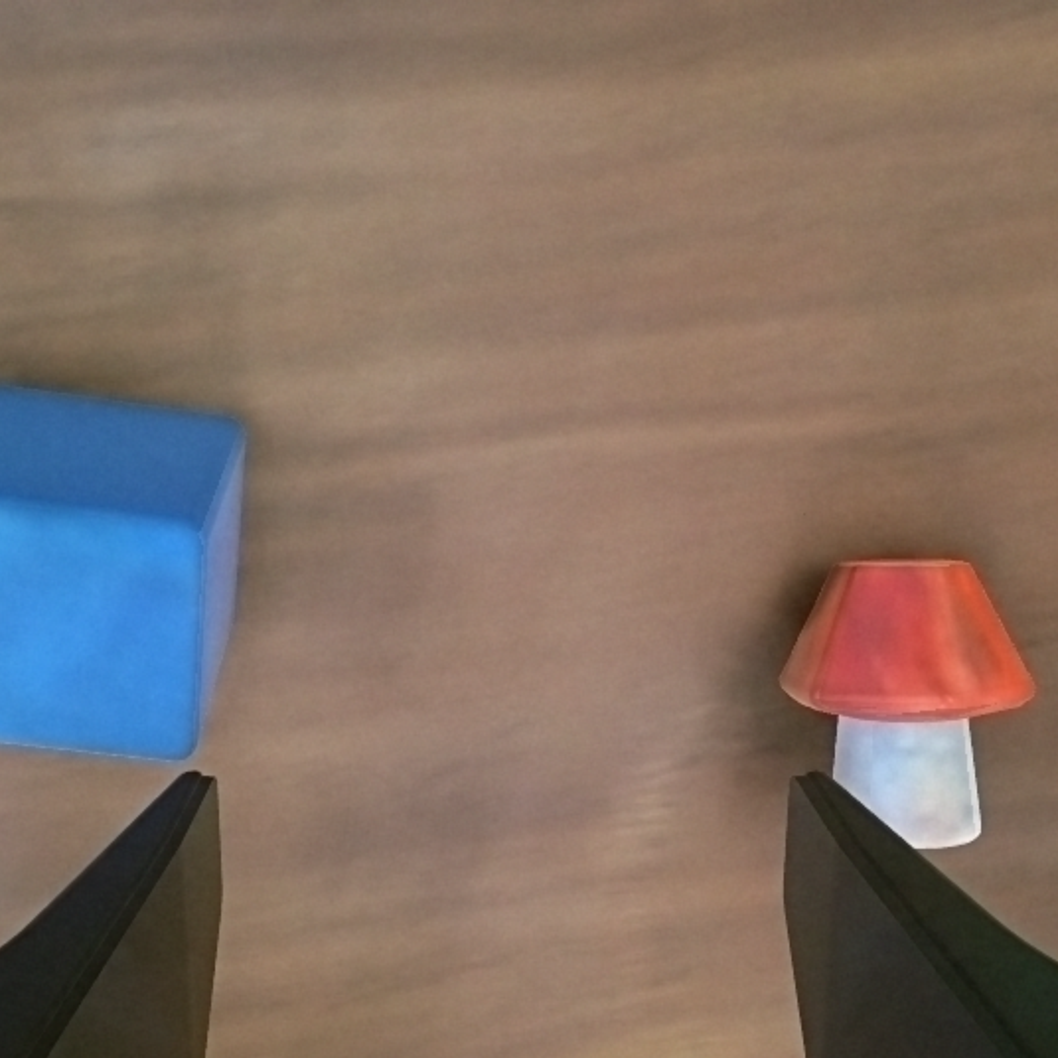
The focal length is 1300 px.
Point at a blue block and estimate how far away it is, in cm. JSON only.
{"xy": [44, 553], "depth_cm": 12.5}
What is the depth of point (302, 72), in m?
0.134
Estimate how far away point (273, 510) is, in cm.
15.8
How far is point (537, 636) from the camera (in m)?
0.166
